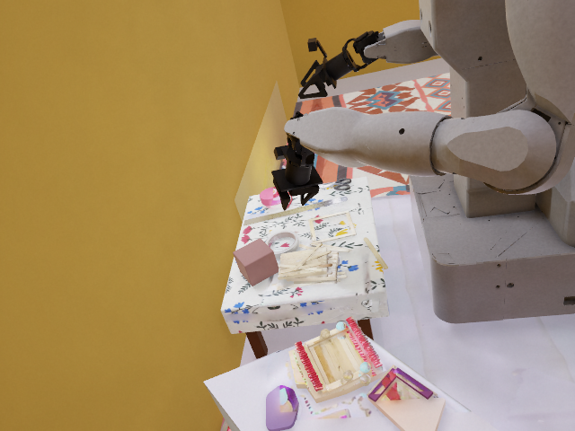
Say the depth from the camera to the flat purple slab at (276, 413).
75.0 centimeters
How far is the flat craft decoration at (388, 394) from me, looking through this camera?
72.4 centimeters
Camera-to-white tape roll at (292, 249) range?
119.1 centimeters
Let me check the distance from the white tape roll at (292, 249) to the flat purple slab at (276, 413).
50.4 centimeters
